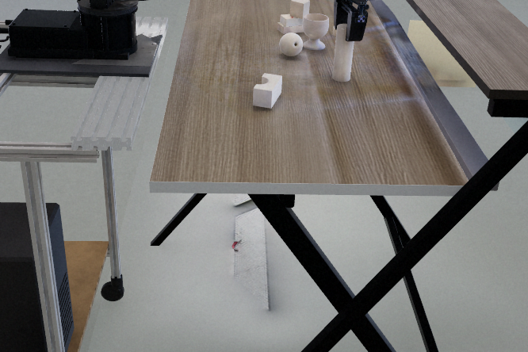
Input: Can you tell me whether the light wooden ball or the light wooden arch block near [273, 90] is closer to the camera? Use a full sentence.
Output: Comparing the light wooden ball with the light wooden arch block near [273, 90], the nearer to the camera is the light wooden arch block.
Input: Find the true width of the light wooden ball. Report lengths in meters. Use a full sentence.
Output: To grasp the light wooden ball, the gripper must open about 0.041 m.
